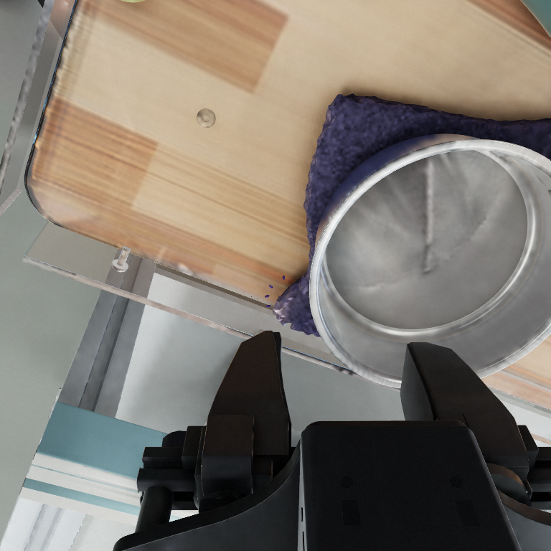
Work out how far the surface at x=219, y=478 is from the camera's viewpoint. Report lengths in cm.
12
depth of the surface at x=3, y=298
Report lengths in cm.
85
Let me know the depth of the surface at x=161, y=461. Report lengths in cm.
13
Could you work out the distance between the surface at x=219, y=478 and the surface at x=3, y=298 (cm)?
84
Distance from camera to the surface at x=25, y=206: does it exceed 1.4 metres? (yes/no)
No
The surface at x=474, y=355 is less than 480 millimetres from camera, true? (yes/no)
Yes
